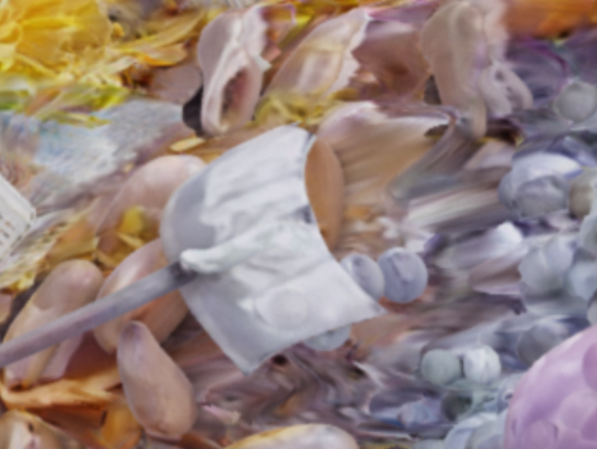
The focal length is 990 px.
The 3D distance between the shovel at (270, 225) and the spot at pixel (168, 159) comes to 1.0 feet.
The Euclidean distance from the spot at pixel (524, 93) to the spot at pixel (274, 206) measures 1.6 feet.
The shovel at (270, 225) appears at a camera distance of 4.6 feet.
